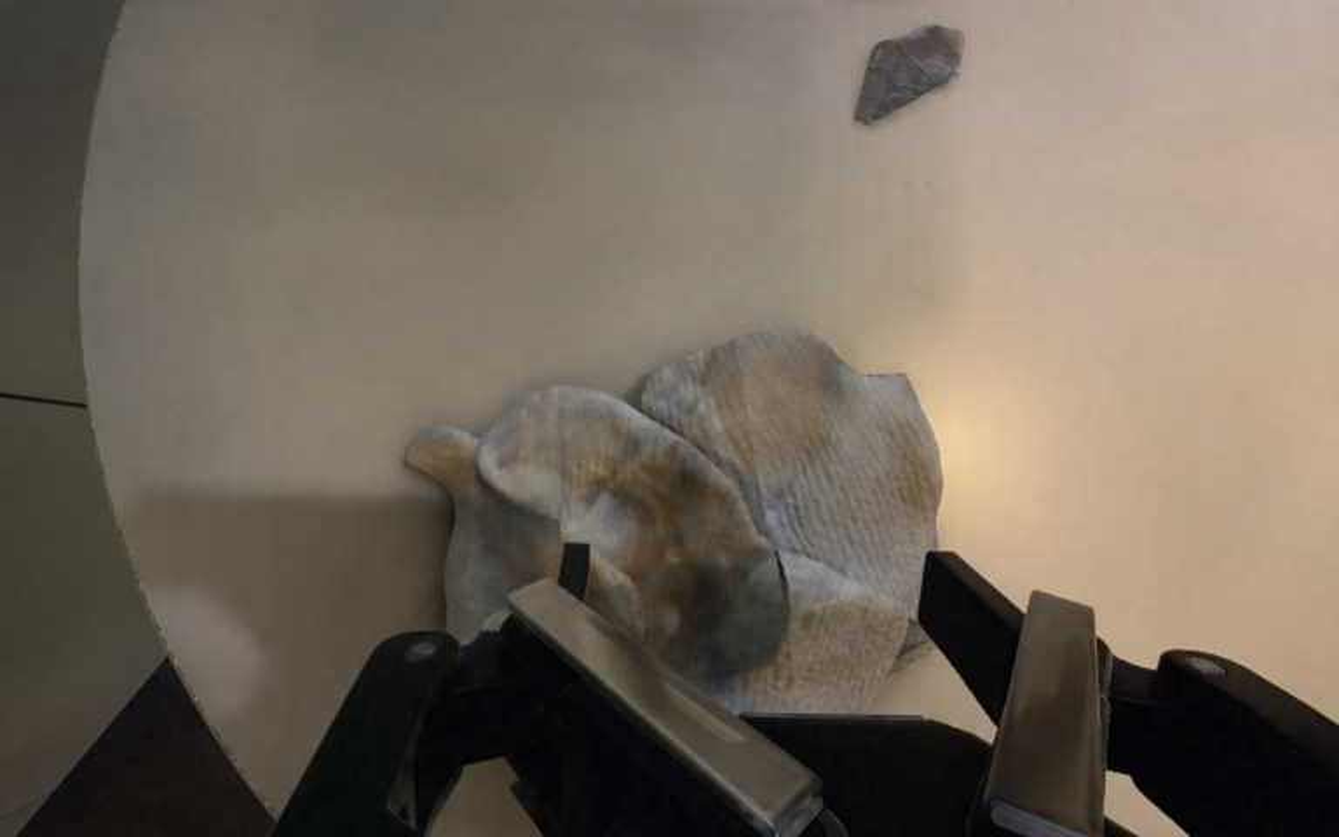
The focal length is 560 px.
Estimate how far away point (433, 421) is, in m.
0.280
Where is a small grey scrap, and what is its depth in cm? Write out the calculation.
Position in the image: (907, 61)
Edge pixels: (861, 89), (963, 38)
Span in pixels = sqrt((963 - 861)**2 + (89 - 38)**2) = 114 px
Physical span ~ 6.4 cm
Depth = focal length * physical span / span in pixels = 560 * 6.4 / 114 = 31.4 cm
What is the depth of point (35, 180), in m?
0.547
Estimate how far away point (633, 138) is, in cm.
29.9
